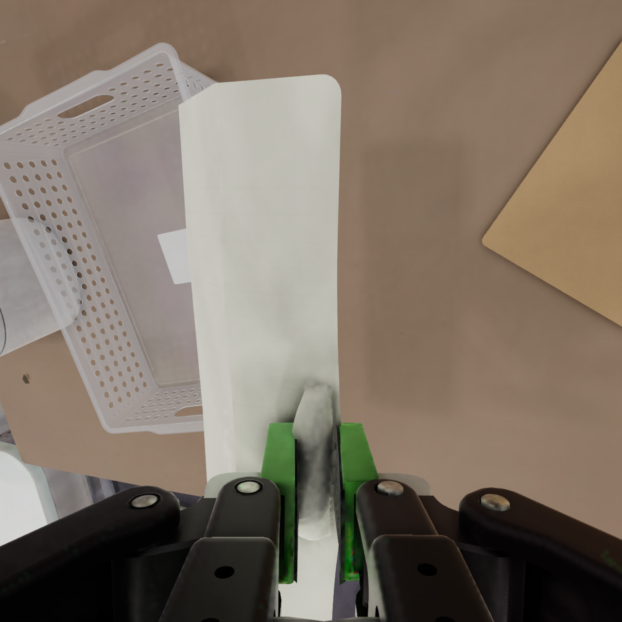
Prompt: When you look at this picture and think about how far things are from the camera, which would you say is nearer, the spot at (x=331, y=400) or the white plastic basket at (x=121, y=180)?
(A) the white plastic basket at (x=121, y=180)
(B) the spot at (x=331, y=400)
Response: (B)

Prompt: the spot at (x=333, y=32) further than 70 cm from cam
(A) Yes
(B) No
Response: (B)

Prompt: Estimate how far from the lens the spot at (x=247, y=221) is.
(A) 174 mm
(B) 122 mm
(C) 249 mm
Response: (B)

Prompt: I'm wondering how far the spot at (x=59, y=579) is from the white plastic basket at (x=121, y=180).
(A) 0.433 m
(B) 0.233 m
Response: (A)

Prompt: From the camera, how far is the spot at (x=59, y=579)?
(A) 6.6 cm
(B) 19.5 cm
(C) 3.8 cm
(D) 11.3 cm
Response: (A)

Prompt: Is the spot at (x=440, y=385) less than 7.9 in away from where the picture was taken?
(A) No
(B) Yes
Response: (A)

